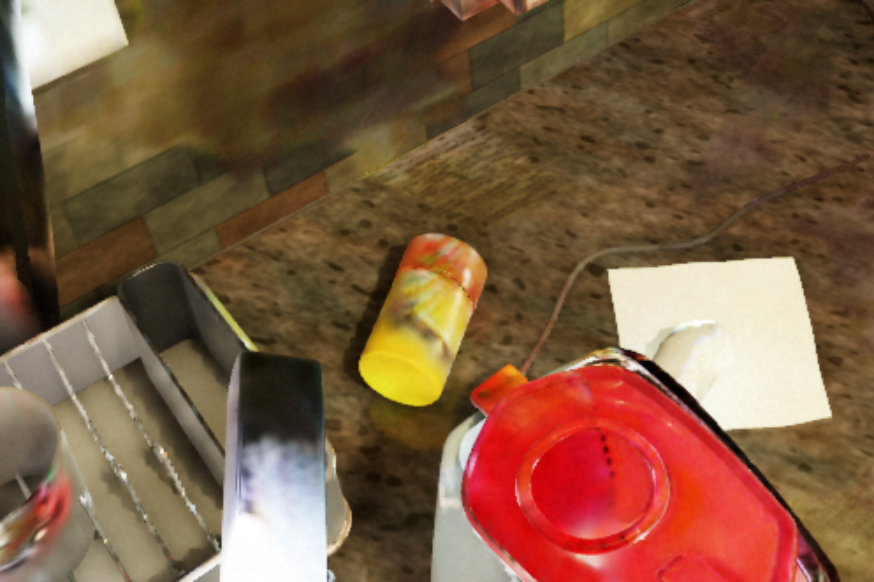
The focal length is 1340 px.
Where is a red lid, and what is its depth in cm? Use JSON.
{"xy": [605, 531], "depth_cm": 71.7}
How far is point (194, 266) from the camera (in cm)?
109.1
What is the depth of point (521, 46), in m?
1.18
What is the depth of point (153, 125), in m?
0.98
